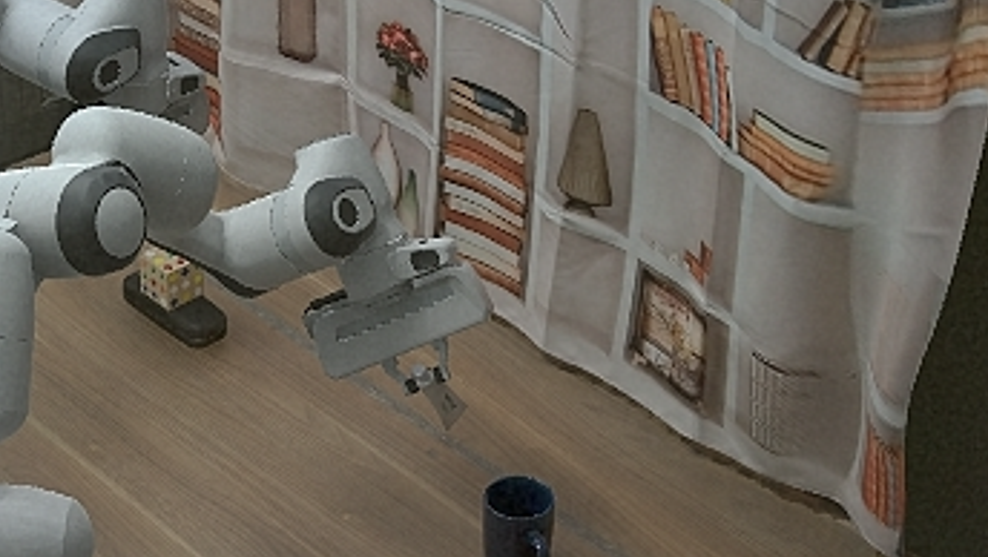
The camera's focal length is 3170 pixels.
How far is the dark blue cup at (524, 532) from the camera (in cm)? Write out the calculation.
Actual size ≈ 7.9 cm
Opposite edges: (482, 532), (554, 532)
Size in the image = 554 − 482 = 72 px
Distance = focal length × actual size ÷ size in the image = 3170 × 7.9 ÷ 72 = 347.8 cm
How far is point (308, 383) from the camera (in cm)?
385.2
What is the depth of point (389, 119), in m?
3.964
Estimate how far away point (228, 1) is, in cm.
407.1
